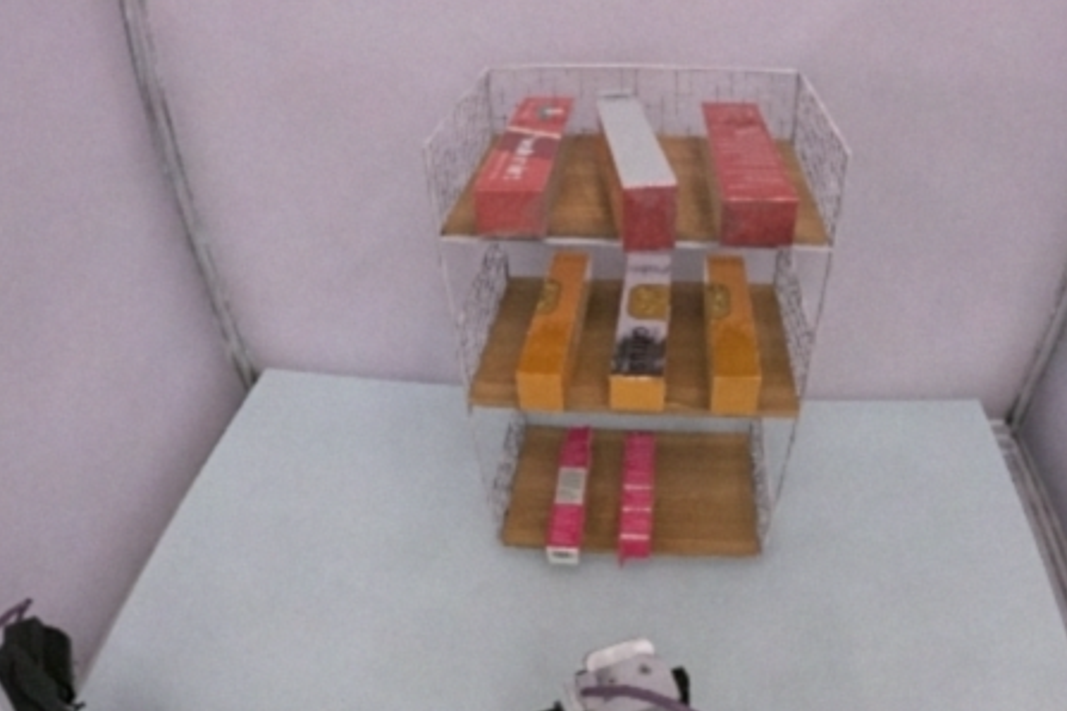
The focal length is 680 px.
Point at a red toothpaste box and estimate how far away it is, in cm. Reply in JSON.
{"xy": [738, 163], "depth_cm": 50.1}
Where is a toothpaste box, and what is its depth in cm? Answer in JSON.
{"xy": [624, 165], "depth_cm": 46.9}
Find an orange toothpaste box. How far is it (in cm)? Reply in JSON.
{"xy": [547, 344], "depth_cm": 58.3}
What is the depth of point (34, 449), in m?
0.549
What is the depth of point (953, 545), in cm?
69.5
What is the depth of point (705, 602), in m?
0.665
